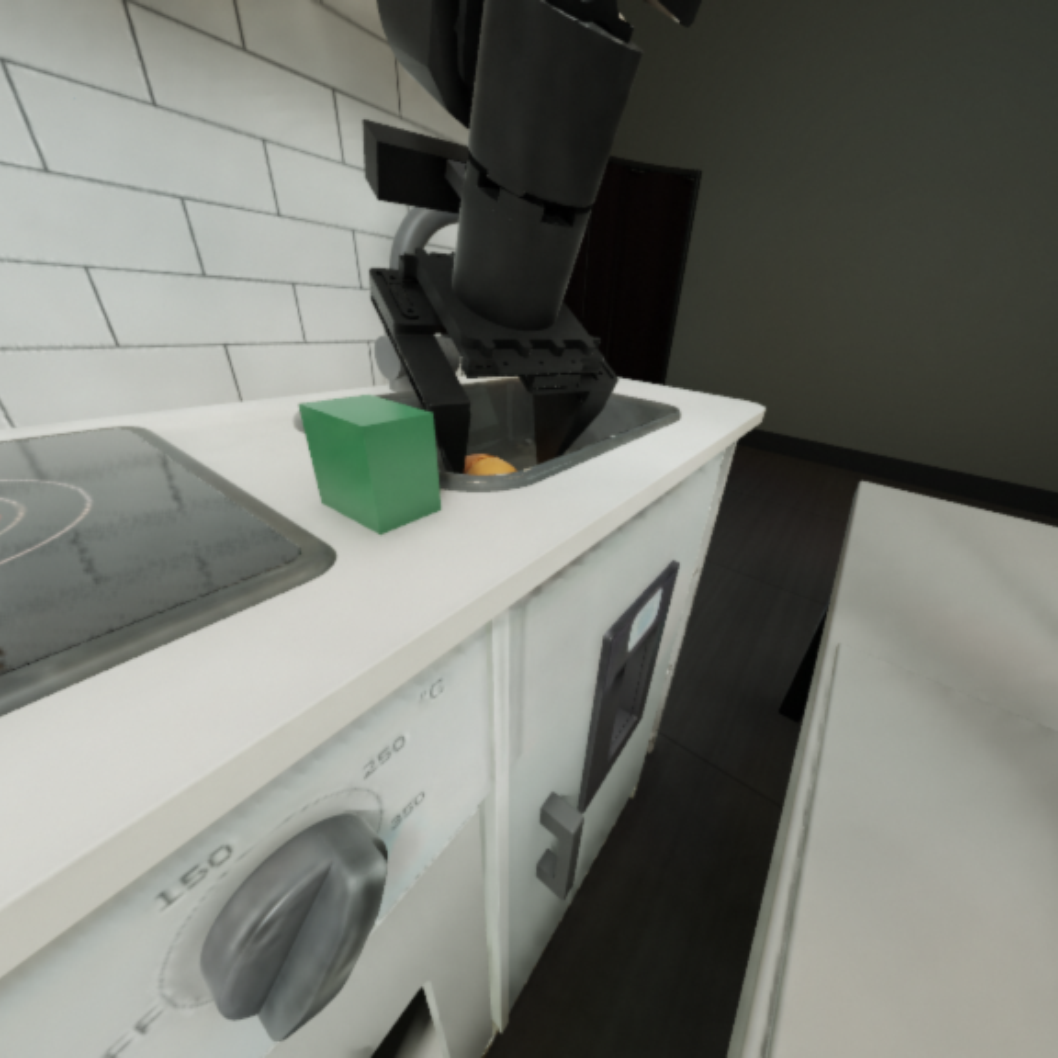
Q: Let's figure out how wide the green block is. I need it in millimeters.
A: That'd be about 46 mm.
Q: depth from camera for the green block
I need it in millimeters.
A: Close to 136 mm.
